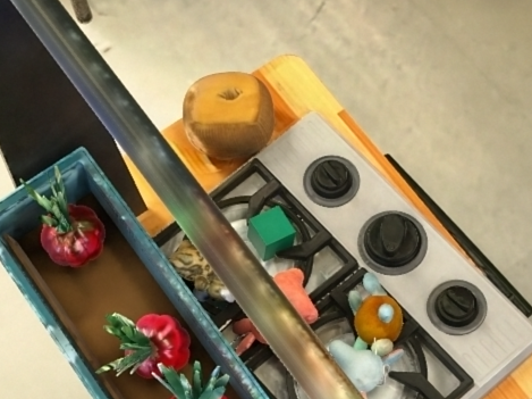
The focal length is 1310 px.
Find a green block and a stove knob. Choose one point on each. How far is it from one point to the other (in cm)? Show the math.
Green block: pixel (281, 235), depth: about 109.4 cm
Stove knob: pixel (386, 234), depth: about 110.6 cm
Offset across the image: about 8.8 cm
Depth offset = 110.6 - 109.4 = 1.2 cm
Straight-line distance = sqrt(offset across the image^2 + depth offset^2) = sqrt(8.8^2 + 1.2^2) = 8.9 cm
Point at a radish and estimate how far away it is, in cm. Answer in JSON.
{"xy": [67, 242], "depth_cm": 97.3}
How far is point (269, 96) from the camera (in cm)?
115.1
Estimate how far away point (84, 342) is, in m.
0.98
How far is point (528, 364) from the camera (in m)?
1.10
